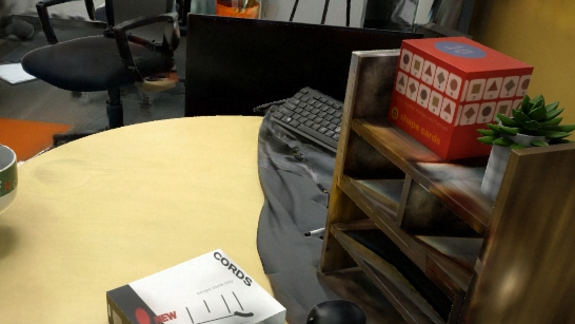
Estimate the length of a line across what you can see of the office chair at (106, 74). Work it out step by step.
Physical span ~ 57.1 cm
Endpoints: (29, 74), (176, 74)
Span in the image = 176 - 29 = 147 px
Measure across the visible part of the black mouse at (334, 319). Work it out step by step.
Physical span ~ 8.5 cm
Endpoints: (306, 319), (366, 319)
Span in the image = 366 - 306 = 60 px
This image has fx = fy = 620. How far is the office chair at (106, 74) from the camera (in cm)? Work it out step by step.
Depth = focal length * physical span / span in the image = 620 * 57.1 / 147 = 240.8 cm
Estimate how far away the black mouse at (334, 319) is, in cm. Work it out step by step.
Depth = focal length * physical span / span in the image = 620 * 8.5 / 60 = 87.8 cm
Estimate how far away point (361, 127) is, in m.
0.81
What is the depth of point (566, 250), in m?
0.65
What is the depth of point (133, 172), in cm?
123.7
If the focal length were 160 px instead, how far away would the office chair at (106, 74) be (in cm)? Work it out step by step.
Depth = focal length * physical span / span in the image = 160 * 57.1 / 147 = 62.1 cm
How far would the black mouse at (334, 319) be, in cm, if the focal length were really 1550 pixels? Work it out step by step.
Depth = focal length * physical span / span in the image = 1550 * 8.5 / 60 = 219.6 cm
